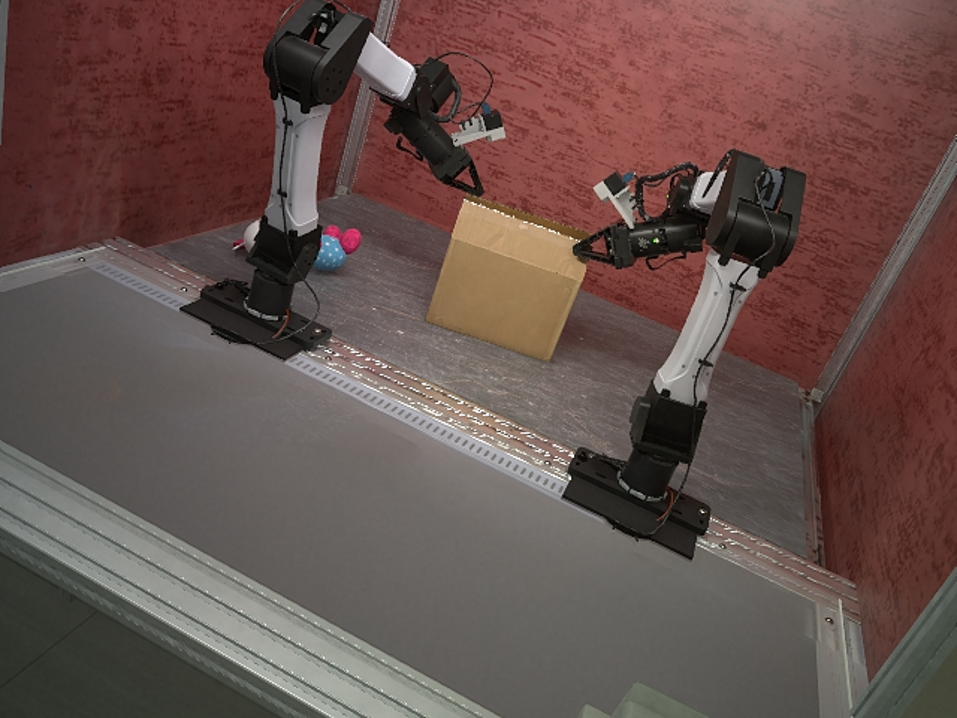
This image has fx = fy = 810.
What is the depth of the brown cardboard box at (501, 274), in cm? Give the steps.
Physical size ≈ 23.1 cm
Edges: (445, 255), (575, 299)
Size in pixels = √((575 − 445)² + (299 − 255)²) = 137 px
Depth = focal length × physical size / size in pixels = 810 × 23.1 / 137 = 136.6 cm
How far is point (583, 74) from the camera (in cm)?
170.5
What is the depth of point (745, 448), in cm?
136.4
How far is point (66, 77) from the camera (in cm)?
109.3
